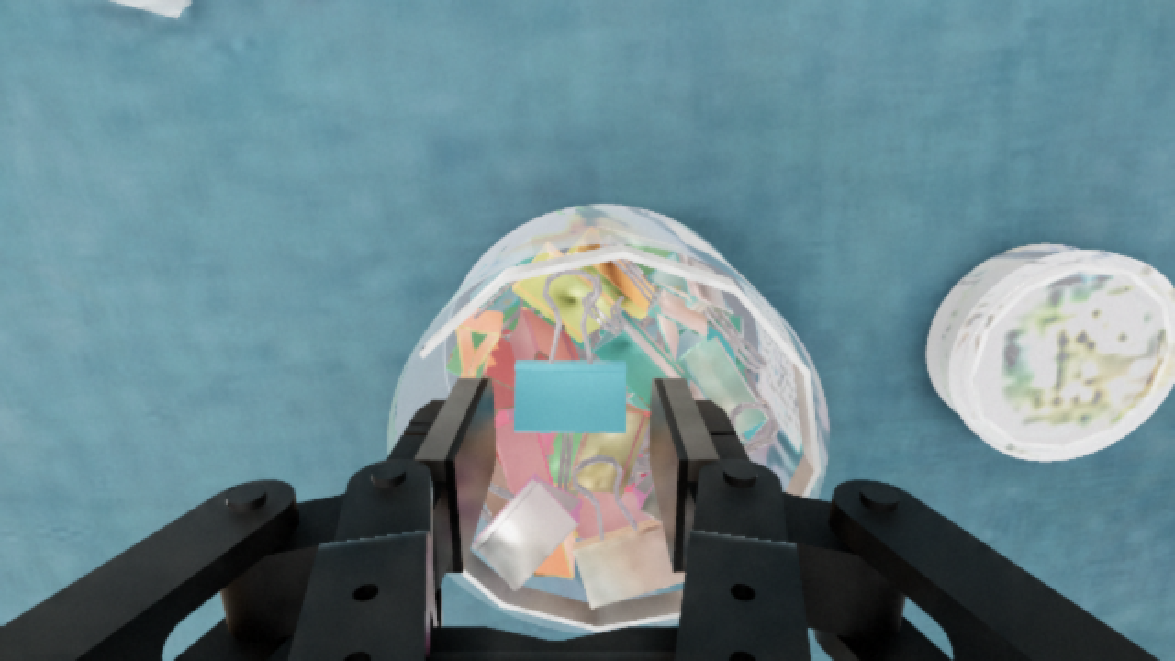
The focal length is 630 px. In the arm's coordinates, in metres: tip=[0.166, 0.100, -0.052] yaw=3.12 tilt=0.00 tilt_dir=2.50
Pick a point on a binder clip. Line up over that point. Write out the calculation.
Binder clip: pixel (593, 393)
Where the gripper would land: (572, 415)
Error right in the image ~ 0.005 m
Error up in the image ~ 0.004 m
Image right, in the arm's axes = (cos(yaw), sin(yaw)) = (cos(3.12), sin(3.12)) = (-1.000, 0.022)
Image up, in the arm's axes = (-sin(yaw), cos(yaw)) = (-0.022, -1.000)
Move = error right * image right + error up * image up = 0.005 * (-1.000, 0.022) + 0.004 * (-0.022, -1.000) = (-0.005, -0.004) m
Target = tip + move = (0.166, 0.100) + (-0.005, -0.004) = (0.161, 0.096) m
Distance to move = sqrt((-0.005)**2 + (-0.004)**2) = 0.006 m
Already lined up (within 0.02 m)? 0.006 < 0.02, so yes
